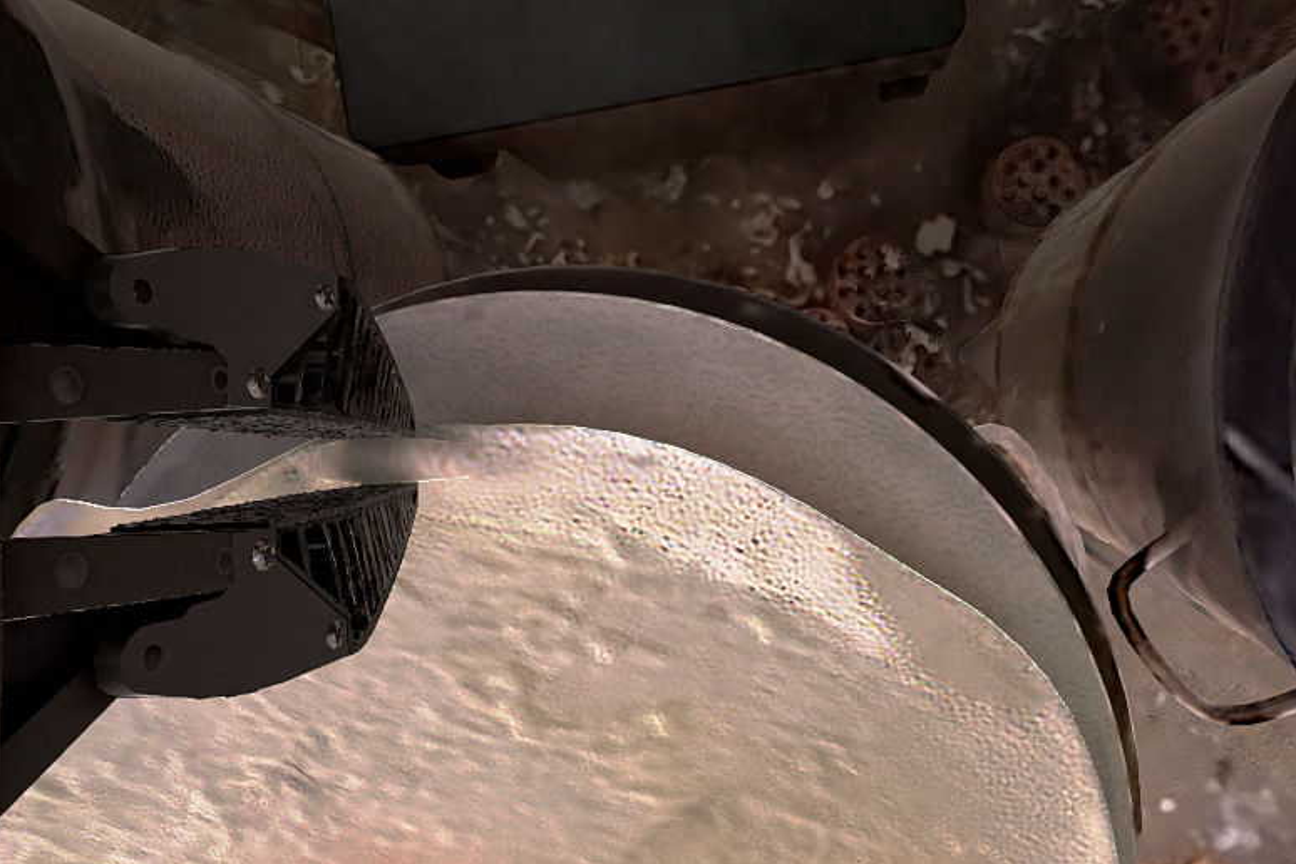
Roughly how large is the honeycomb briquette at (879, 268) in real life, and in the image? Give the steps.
Physical size ≈ 10.5 cm
Edge pixels: (879, 232), (879, 324)
Size in pixels = 324 − 232 = 92 px
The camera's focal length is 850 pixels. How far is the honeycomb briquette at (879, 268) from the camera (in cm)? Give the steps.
Distance from the camera = focal length × physical size / size in pixels = 850 × 10.5 / 92 = 97.0 cm
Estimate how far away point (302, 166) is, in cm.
59.1
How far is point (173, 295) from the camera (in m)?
0.110
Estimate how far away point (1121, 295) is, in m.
0.443
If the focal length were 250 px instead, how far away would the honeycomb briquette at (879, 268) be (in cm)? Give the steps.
Distance from the camera = focal length × physical size / size in pixels = 250 × 10.5 / 92 = 28.5 cm
